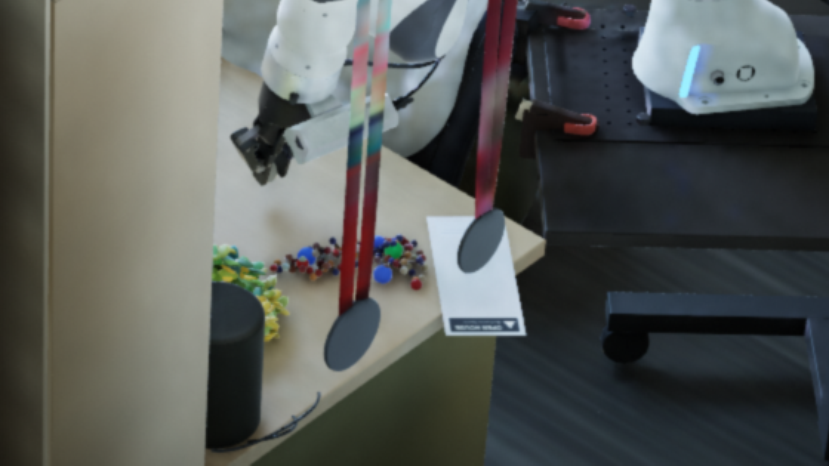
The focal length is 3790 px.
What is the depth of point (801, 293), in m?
5.578
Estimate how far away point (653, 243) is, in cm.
448.3
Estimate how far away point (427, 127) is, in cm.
455.1
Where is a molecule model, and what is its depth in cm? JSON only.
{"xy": [391, 250], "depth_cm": 435.4}
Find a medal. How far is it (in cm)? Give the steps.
Position in the image: (475, 243)
Edges: (464, 272), (496, 208)
Span in pixels = √((496 − 464)² + (272 − 208)²) = 72 px
Actual span ≈ 7.7 cm
Depth = focal length × actual span ÷ span in pixels = 3790 × 7.7 ÷ 72 = 405.3 cm
